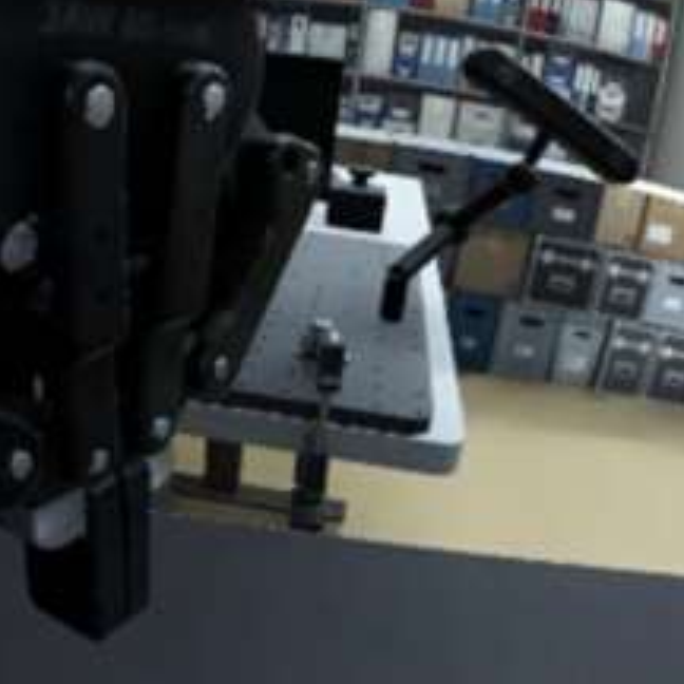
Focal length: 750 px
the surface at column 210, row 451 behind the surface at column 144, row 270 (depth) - 1.498 meters
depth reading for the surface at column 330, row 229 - 1.030 meters
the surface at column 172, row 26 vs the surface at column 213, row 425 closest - the surface at column 172, row 26
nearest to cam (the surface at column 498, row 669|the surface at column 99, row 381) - the surface at column 99, row 381
